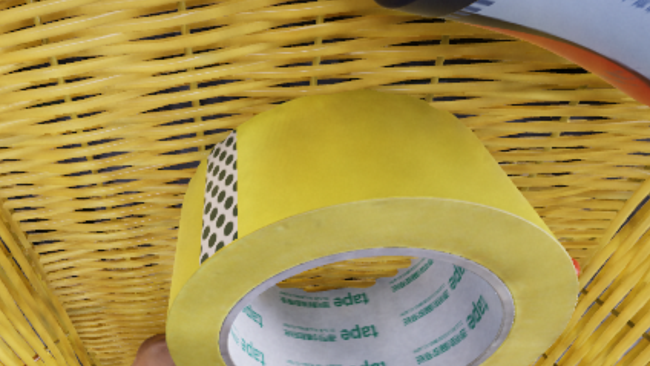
- Estimate, in the real 3D scene, the distance from the yellow tape roll at (474,247) to point (574,356).
- about 5.3 in
- 2 in — is the yellow tape roll at (474,247) closer than that to the camera? Write 1 for yes and 0 for no.
- 0
- Find the depth of point (22,290).
- about 5.4 in
- Which object, point (384,336) or point (541,293), has more distance to the camera?
- point (384,336)
- Tell me the distance from the viewpoint to point (647,336).
- about 7.0 in
